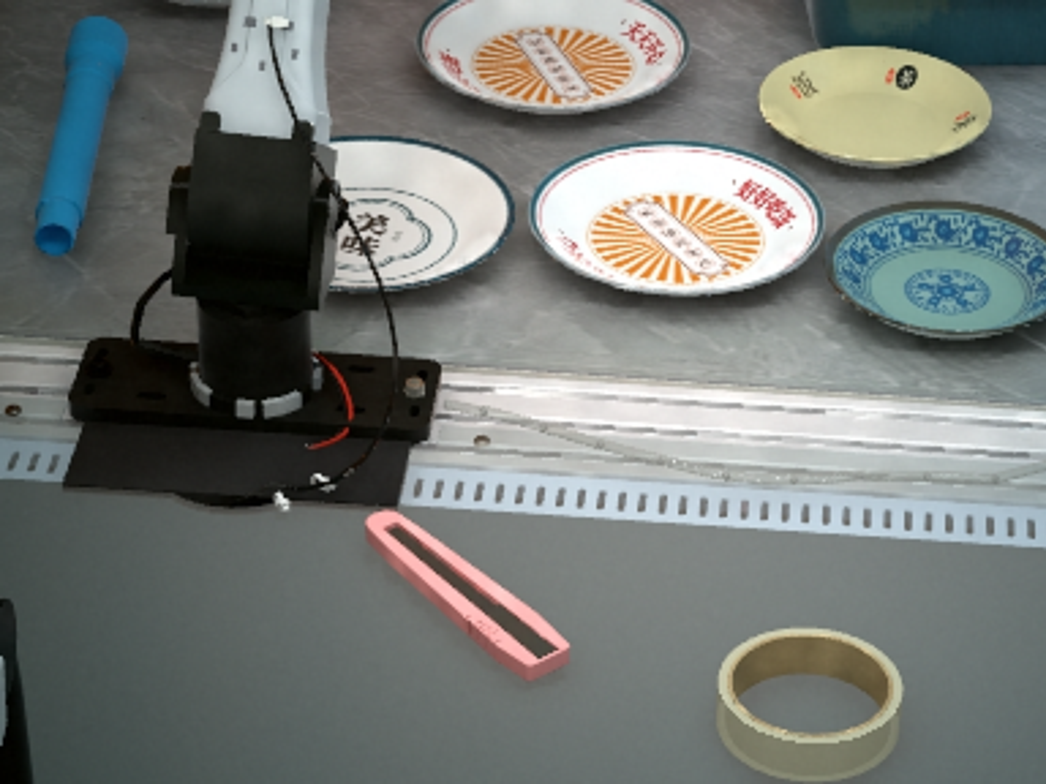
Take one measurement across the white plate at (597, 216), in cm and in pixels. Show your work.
True size ≈ 17.7 cm
Edge pixels: (528, 217), (825, 217)
Size in pixels = 825 − 528 = 297 px
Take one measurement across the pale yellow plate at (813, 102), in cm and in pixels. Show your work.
True size ≈ 14.6 cm
Edge pixels: (760, 107), (990, 107)
Size in pixels = 990 − 760 = 230 px
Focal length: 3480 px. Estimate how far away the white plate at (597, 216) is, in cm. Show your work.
Distance = focal length × true size / size in pixels = 3480 × 17.7 / 297 = 207.4 cm
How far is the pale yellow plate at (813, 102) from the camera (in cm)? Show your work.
Distance = focal length × true size / size in pixels = 3480 × 14.6 / 230 = 220.9 cm
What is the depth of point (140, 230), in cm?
208.2
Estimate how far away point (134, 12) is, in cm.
231.3
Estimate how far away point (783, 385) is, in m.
1.97
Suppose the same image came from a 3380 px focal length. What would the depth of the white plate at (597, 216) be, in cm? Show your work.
Distance = focal length × true size / size in pixels = 3380 × 17.7 / 297 = 201.4 cm
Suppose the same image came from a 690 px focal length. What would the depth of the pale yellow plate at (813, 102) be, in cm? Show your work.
Distance = focal length × true size / size in pixels = 690 × 14.6 / 230 = 43.8 cm
